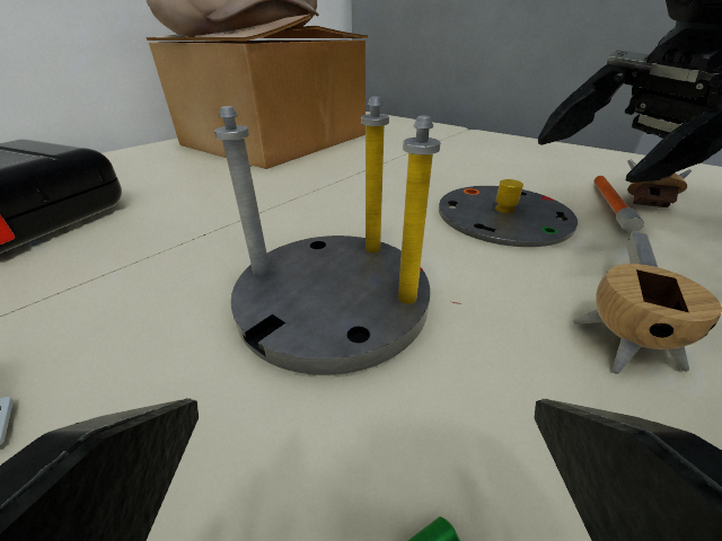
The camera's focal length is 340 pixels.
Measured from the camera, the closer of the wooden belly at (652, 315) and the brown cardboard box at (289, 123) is the wooden belly.
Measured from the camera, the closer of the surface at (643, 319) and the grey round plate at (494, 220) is the surface at (643, 319).
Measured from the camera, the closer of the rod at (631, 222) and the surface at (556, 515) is the surface at (556, 515).
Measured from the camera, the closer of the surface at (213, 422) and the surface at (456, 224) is the surface at (213, 422).
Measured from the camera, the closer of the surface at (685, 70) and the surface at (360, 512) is the surface at (360, 512).
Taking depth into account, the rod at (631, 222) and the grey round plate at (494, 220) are 12.1 cm apart.
